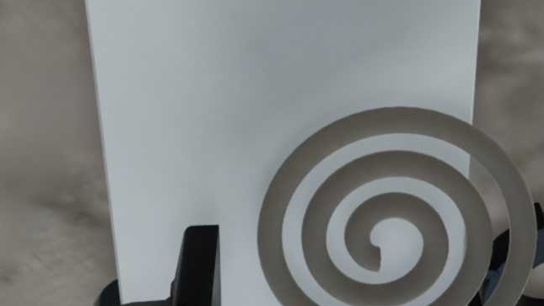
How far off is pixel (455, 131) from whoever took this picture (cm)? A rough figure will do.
15 cm.
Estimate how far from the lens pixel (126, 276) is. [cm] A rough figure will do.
17 cm.
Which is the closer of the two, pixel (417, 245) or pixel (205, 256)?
Pixel (205, 256).
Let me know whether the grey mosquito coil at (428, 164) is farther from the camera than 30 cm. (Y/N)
N.
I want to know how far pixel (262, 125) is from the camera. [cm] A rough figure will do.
16 cm.
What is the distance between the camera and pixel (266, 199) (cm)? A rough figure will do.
16 cm.
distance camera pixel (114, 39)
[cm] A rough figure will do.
15 cm.
